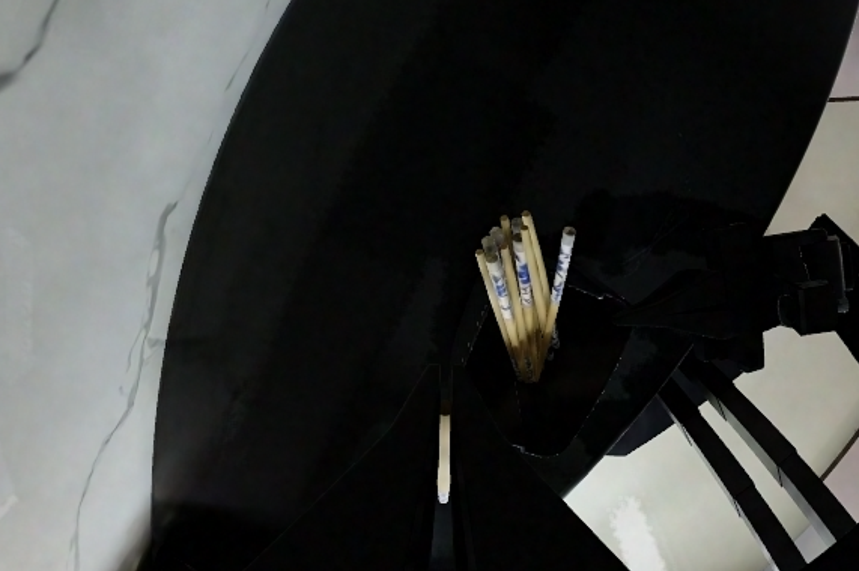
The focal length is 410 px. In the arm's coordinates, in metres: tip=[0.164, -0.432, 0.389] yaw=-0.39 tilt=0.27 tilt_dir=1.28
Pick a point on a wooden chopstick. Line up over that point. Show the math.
Wooden chopstick: pixel (563, 271)
Going straight down, the gripper lands at: (458, 226)
Offset right in the picture ~ 0.069 m
Offset up in the picture ~ -0.006 m
Picture right, in the arm's axes = (cos(yaw), sin(yaw)) = (cos(-0.39), sin(-0.39)) = (0.925, -0.380)
Picture up, in the arm's axes = (-sin(yaw), cos(yaw)) = (0.380, 0.925)
Move = offset right * picture right + offset up * picture up = 0.069 * (0.925, -0.380) + (-0.006) * (0.380, 0.925) = (0.062, -0.032) m
Goal = tip + move = (0.164, -0.432) + (0.062, -0.032) = (0.226, -0.464) m
Length of the move = sqrt(0.062**2 + (-0.032)**2) = 0.070 m
Lined up to begin with (within 0.02 m)? 0.070 >= 0.02, so no
